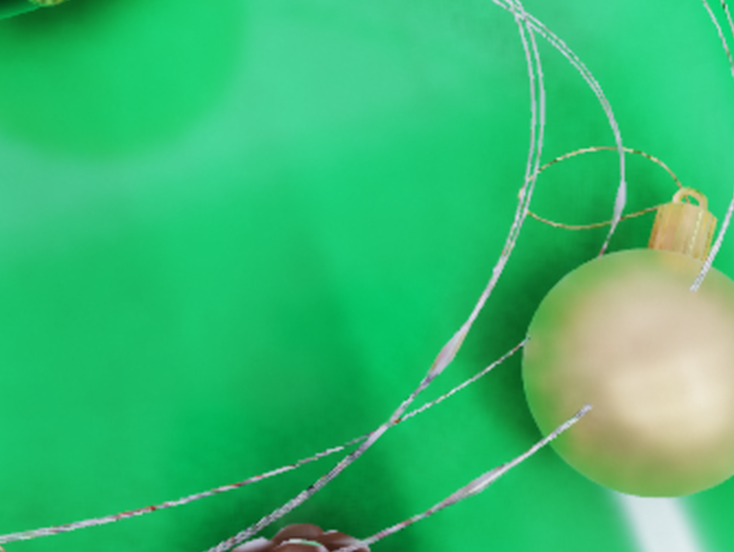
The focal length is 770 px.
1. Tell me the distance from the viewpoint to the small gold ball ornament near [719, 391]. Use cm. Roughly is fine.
9 centimeters.
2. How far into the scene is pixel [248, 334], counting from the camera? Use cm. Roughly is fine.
12 centimeters.
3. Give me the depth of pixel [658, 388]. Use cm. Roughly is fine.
9 centimeters.
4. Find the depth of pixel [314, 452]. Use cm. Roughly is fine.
12 centimeters.
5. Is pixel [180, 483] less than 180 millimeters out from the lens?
Yes.
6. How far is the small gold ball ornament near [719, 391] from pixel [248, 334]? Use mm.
69 millimeters.
